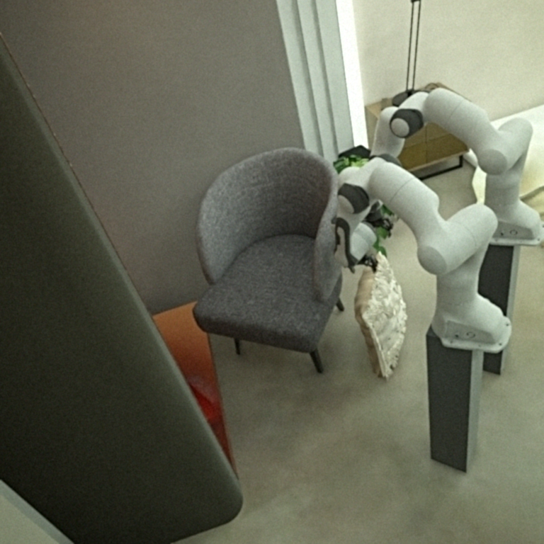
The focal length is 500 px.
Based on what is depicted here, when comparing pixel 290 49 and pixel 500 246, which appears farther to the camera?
pixel 290 49

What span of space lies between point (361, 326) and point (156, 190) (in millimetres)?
1211

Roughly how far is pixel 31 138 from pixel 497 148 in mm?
1288

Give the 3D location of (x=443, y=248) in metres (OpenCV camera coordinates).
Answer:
(0.427, -0.059, 1.259)

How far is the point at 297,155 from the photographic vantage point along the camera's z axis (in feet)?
7.79

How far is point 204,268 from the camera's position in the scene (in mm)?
2392

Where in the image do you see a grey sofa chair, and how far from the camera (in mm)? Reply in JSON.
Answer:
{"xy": [268, 237], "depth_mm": 2624}

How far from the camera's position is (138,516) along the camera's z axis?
1.82m

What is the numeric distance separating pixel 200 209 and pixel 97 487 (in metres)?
1.24

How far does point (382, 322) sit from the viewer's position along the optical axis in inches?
85.82

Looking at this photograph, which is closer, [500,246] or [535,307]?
[500,246]

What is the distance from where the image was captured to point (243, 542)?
193.6 cm

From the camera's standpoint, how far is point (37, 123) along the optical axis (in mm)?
1031

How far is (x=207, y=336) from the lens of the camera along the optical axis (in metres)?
2.75

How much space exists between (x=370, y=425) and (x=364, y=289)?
59.1cm

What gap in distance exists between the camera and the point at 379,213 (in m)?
2.20

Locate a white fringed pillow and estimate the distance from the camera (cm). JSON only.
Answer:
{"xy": [388, 319], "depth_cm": 221.4}

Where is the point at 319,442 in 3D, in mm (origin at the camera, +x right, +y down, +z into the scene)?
(207, 737, 2181)

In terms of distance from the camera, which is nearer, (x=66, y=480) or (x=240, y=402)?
(x=66, y=480)

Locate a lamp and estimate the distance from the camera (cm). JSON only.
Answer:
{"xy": [398, 100], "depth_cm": 336.3}
